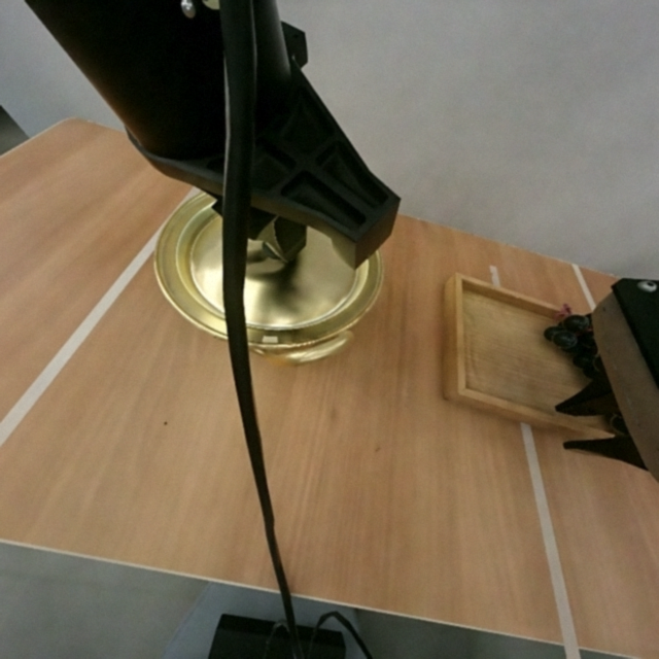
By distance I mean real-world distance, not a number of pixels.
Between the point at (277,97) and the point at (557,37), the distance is 30.9 cm.
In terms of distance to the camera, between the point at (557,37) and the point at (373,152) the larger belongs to the point at (373,152).
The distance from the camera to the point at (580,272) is 37.5 cm.
